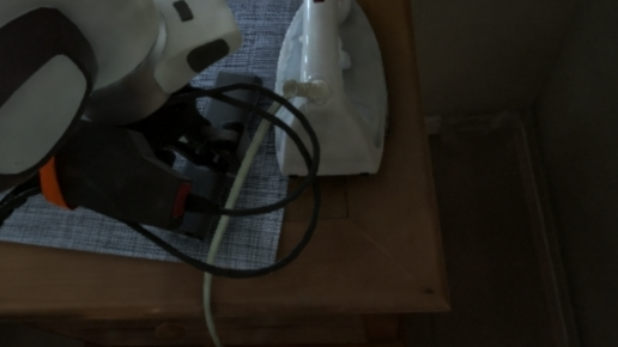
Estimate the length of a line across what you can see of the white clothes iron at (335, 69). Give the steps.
Actual size ≈ 11.0 cm
Edge pixels: (278, 69), (385, 69)
Apparent size = 385 - 278 = 107 px
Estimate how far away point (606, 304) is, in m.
0.827
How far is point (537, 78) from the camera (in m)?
1.038
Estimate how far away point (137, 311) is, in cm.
54.6
